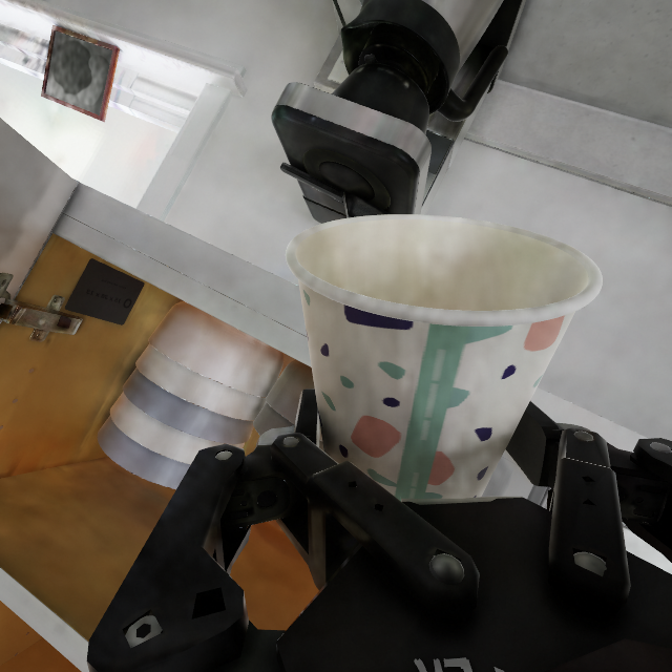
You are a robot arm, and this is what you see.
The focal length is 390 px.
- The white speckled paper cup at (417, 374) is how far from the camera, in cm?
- 9.2 cm
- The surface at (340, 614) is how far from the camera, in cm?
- 6.7 cm
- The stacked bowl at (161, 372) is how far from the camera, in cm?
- 44.2 cm
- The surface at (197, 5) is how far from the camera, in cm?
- 80.4 cm
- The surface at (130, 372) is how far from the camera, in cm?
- 51.5 cm
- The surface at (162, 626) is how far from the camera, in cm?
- 6.1 cm
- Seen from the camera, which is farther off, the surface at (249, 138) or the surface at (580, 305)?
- The surface at (249, 138)
